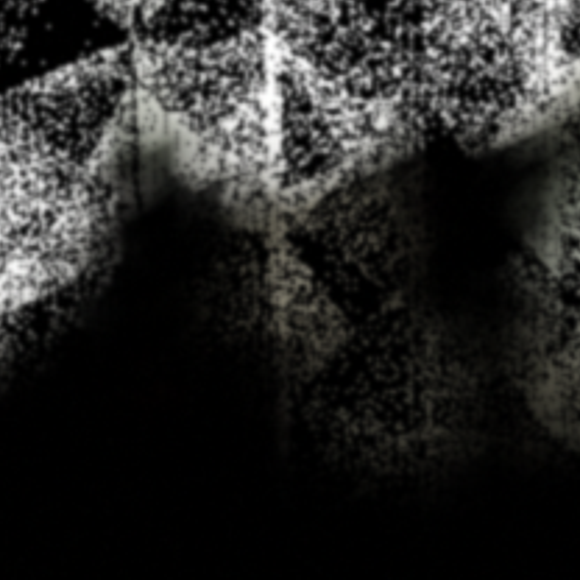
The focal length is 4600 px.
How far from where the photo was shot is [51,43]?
1954 mm

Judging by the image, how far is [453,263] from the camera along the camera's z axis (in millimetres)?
2042

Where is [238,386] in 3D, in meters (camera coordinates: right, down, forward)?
(-0.023, 0.043, 2.046)

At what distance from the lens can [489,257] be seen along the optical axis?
2.04 m

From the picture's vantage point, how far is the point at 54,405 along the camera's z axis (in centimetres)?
203.0

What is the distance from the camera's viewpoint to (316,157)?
2005 mm

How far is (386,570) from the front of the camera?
2.10 m

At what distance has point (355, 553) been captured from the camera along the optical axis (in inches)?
82.55

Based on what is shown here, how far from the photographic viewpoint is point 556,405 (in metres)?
2.96

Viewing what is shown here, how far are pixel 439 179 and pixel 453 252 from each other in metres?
0.04

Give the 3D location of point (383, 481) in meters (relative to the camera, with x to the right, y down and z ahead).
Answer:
(0.042, 0.087, 2.083)

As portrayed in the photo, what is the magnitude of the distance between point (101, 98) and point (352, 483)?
0.23 meters

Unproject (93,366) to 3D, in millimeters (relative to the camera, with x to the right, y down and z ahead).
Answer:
(-86, 34, 2026)

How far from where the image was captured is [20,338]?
201.2 centimetres
